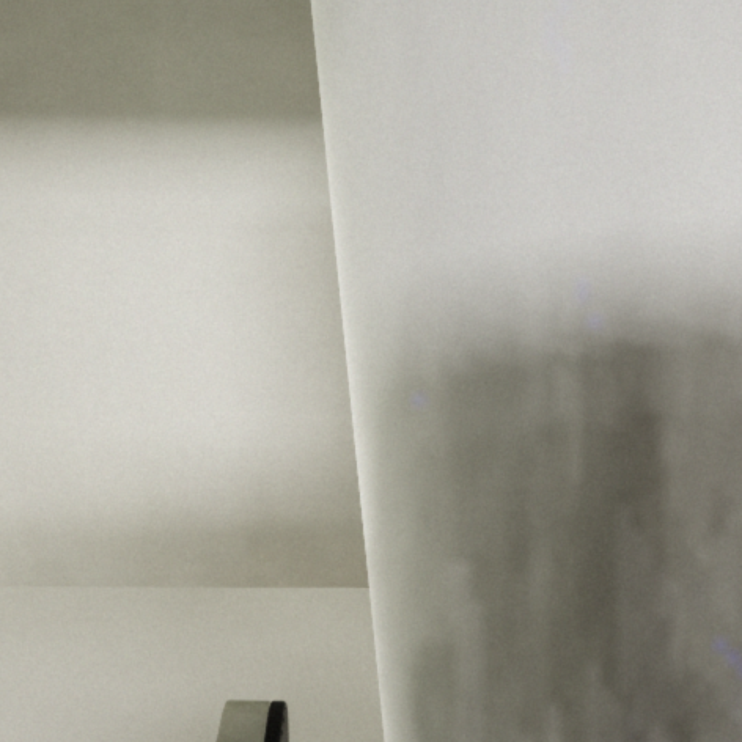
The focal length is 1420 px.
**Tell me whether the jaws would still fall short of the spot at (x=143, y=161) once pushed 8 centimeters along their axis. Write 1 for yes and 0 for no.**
1

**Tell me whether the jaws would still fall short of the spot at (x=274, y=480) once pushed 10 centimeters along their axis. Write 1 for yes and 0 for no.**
1

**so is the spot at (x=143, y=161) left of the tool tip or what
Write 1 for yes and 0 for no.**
1

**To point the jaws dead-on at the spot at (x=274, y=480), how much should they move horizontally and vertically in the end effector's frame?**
5.6 centimeters to the left and 1.8 centimeters down.

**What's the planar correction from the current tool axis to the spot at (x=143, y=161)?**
8.4 centimeters to the left and 5.5 centimeters up.

